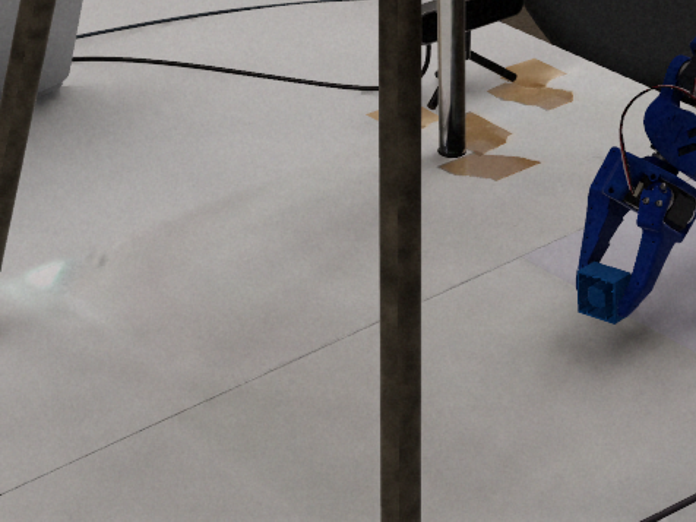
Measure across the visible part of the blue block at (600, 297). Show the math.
Actual size ≈ 3.7 cm
Edge pixels: (598, 318), (605, 264)
Apparent size = √((605 - 598)² + (318 - 264)²) = 54 px
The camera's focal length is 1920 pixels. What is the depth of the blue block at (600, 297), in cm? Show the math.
Depth = focal length · actual size / apparent size = 1920 · 3.7 / 54 = 131.6 cm
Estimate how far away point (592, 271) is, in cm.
130.9
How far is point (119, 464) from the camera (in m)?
1.198
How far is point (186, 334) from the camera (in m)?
1.330
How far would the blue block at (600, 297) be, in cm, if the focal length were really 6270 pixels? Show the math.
Depth = focal length · actual size / apparent size = 6270 · 3.7 / 54 = 429.6 cm
